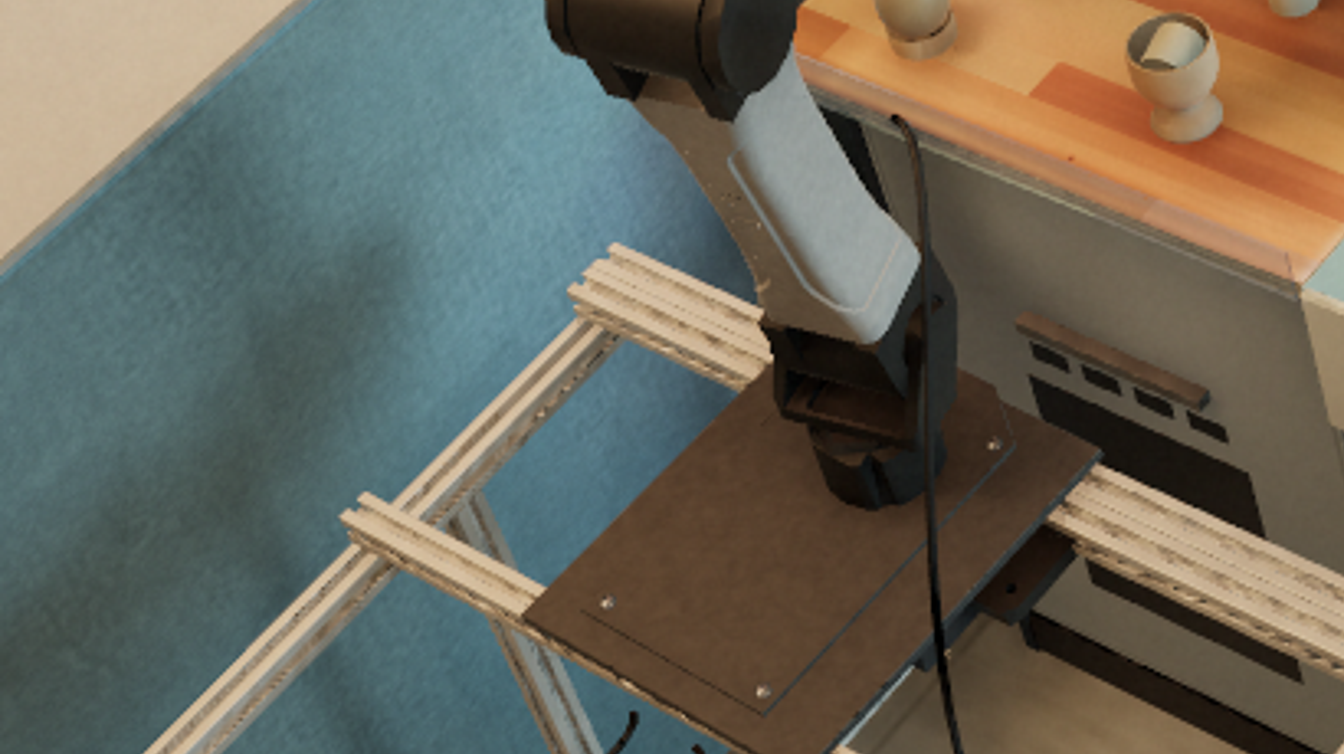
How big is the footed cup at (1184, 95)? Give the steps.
Real size ≈ 7.2 cm
Edge pixels: (1157, 15), (1199, 140)
Apparent size = sqrt((1199 - 1157)^2 + (140 - 15)^2) = 132 px
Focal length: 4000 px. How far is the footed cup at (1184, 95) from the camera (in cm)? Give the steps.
Distance = focal length * real size / apparent size = 4000 * 7.2 / 132 = 218.2 cm
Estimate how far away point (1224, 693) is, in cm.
251.1
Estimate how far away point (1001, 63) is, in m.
2.26
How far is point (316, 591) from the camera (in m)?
2.02
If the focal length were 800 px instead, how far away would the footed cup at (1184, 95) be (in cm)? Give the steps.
Distance = focal length * real size / apparent size = 800 * 7.2 / 132 = 43.6 cm
